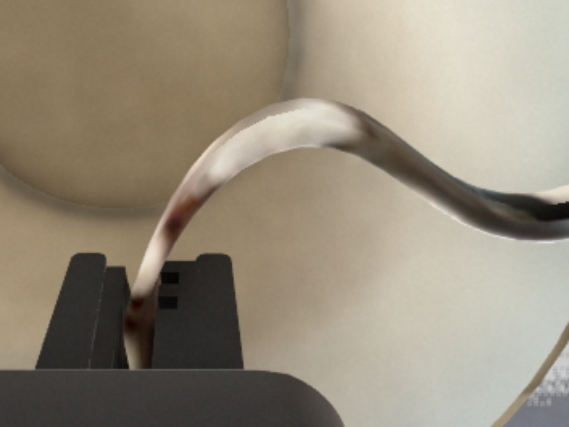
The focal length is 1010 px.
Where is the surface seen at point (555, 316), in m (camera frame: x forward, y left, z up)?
(0.156, -0.041, -0.016)

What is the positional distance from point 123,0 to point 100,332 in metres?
0.13

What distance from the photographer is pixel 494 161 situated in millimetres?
160

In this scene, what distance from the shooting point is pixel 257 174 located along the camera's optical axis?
0.717 feet

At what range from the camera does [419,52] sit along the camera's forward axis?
0.556ft

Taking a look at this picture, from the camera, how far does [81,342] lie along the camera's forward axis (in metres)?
0.09

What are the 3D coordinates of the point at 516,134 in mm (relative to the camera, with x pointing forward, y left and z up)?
(157, -36, 12)

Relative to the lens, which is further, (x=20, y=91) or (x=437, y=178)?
(x=20, y=91)

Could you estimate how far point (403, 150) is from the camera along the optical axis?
0.10 m

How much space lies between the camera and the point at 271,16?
0.21 meters

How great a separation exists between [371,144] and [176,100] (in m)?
0.13

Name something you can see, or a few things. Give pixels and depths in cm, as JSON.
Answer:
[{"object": "thin wavy strip", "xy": [303, 123], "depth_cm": 9.4}]

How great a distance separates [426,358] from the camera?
16.7 centimetres

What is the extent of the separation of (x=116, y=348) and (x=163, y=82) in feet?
0.42

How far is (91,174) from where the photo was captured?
0.740 feet

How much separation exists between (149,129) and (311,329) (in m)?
0.07

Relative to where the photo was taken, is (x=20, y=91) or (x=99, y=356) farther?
(x=20, y=91)

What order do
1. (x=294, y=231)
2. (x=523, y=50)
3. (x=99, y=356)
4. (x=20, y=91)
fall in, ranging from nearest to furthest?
1. (x=99, y=356)
2. (x=523, y=50)
3. (x=294, y=231)
4. (x=20, y=91)
